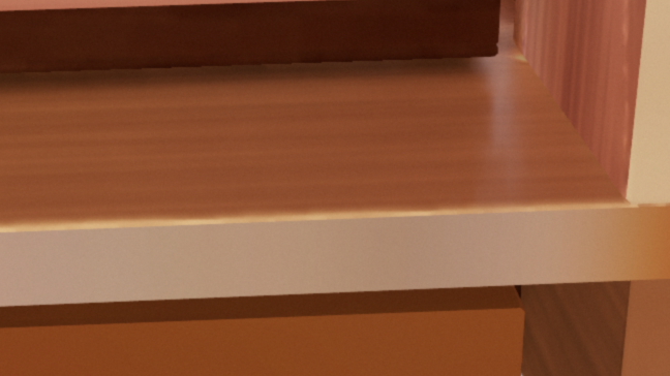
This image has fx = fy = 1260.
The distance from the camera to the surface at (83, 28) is 40 cm.
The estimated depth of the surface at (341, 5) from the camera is 41 cm.
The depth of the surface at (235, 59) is 41 cm.
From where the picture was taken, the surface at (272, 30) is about 41 cm away.
